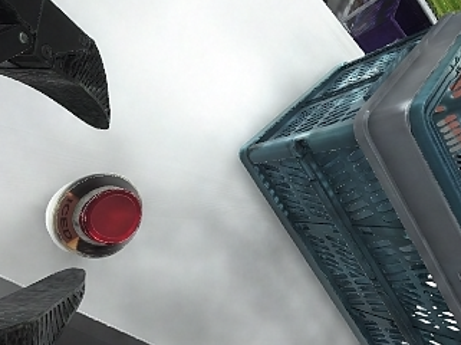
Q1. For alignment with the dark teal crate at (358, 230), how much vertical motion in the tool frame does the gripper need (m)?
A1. Down 0.032 meters.

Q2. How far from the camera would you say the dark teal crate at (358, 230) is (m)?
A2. 0.370 meters.

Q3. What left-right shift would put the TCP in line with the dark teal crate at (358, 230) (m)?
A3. Right 0.205 meters.

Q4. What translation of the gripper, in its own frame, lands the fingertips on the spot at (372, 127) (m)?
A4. Right 0.189 meters, up 0.060 meters and forward 0.075 meters.

